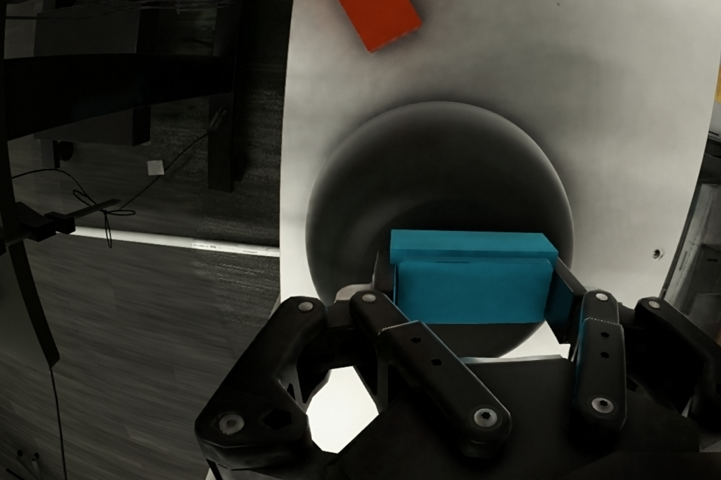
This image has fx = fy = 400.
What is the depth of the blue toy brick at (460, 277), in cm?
15.1
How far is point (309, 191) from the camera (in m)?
0.246
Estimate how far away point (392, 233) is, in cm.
15.7
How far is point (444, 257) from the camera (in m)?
0.144
